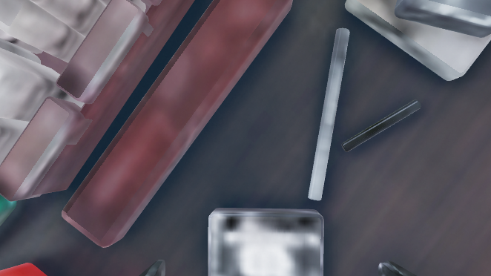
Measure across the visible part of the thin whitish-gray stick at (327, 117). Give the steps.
True size: about 8.4 cm
Edge pixels: (314, 200), (343, 28)
Size in the image = sqrt((343 - 314)^2 + (200 - 28)^2) = 174 px
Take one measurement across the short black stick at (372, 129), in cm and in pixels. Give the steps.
True size: about 4.3 cm
Edge pixels: (342, 148), (419, 102)
Size in the image = sqrt((419 - 342)^2 + (148 - 102)^2) = 90 px
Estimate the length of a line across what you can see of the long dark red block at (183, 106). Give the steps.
True size: about 3.0 cm
Edge pixels: (152, 84), (206, 123)
Size in the image = sqrt((206 - 152)^2 + (123 - 84)^2) = 67 px
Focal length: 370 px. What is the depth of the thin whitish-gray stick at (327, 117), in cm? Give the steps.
Depth = focal length * true size / size in the image = 370 * 8.4 / 174 = 17.9 cm
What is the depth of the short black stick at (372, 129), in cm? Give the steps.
Depth = focal length * true size / size in the image = 370 * 4.3 / 90 = 17.7 cm
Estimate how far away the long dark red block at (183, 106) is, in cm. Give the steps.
Depth = focal length * true size / size in the image = 370 * 3.0 / 67 = 16.6 cm
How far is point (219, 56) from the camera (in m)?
0.16
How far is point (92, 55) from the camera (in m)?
0.15
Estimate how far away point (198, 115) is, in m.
0.17
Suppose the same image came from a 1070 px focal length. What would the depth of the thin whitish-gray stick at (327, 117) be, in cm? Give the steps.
Depth = focal length * true size / size in the image = 1070 * 8.4 / 174 = 51.7 cm
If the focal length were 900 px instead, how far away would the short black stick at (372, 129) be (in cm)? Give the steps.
Depth = focal length * true size / size in the image = 900 * 4.3 / 90 = 43.0 cm
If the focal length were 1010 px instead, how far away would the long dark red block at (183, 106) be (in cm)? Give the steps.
Depth = focal length * true size / size in the image = 1010 * 3.0 / 67 = 45.2 cm
